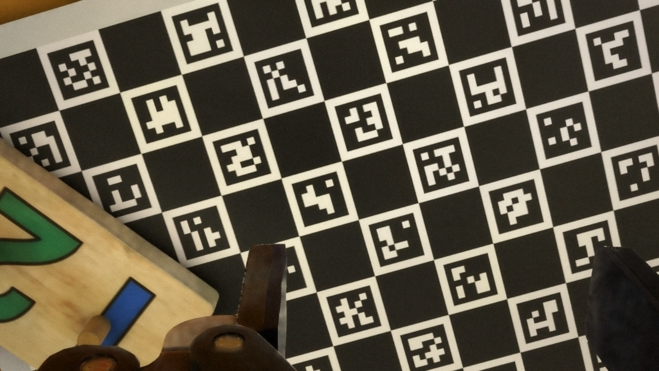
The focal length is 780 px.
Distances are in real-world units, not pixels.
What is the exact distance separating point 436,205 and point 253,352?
14.6 centimetres

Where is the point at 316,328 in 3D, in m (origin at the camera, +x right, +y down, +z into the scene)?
(-0.004, 0.048, 0.261)

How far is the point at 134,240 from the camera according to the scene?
244mm

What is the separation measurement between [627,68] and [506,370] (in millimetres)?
106

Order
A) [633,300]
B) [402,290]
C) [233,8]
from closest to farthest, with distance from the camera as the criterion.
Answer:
1. [633,300]
2. [233,8]
3. [402,290]

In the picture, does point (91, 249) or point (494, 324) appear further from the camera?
point (494, 324)

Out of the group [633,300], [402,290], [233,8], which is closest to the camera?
[633,300]

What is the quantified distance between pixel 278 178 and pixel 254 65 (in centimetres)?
3.6

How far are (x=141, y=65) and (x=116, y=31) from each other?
1.2cm

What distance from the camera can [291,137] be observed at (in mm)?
246

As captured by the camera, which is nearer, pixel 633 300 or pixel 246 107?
pixel 633 300

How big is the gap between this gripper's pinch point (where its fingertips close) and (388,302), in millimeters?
91

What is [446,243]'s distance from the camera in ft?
0.834

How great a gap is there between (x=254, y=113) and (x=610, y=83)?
111 mm

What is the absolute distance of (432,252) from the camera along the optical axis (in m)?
0.255

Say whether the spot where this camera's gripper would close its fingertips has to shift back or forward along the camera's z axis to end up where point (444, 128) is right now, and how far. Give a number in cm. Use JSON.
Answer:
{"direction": "forward", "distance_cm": 7.5}

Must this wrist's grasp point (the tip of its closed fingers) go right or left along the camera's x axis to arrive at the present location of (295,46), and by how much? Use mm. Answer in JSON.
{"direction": "left", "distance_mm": 33}

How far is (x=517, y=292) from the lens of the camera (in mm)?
259

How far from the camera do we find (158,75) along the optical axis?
0.241m

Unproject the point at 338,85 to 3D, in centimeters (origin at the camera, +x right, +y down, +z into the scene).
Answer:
(0.3, -3.1, 24.2)

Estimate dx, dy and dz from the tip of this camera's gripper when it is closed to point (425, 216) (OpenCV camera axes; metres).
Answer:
(0.008, -0.009, 0.082)

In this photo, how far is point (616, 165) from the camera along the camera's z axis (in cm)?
24.9

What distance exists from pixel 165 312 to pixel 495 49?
0.131 metres

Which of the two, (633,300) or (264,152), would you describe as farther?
(264,152)

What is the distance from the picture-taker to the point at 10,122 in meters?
0.243

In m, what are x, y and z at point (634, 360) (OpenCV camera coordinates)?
(0.056, 0.032, 0.144)

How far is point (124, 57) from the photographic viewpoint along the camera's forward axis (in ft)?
0.785
